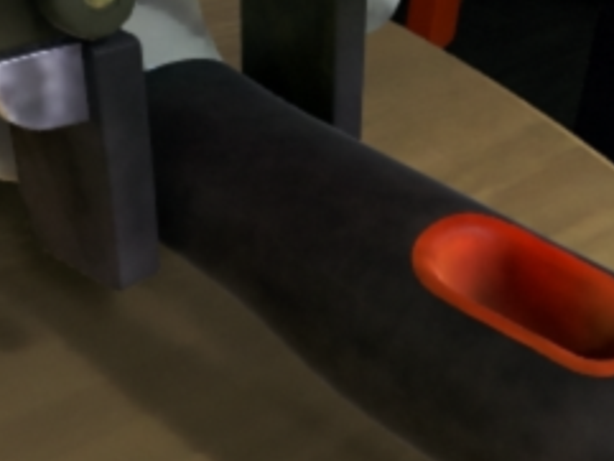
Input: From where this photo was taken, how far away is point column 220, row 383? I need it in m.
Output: 0.189 meters
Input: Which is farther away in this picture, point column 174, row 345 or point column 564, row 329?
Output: point column 174, row 345
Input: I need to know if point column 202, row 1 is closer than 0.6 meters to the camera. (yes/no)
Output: yes
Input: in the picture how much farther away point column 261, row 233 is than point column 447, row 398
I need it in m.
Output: 0.021 meters
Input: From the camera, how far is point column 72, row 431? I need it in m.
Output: 0.178 meters
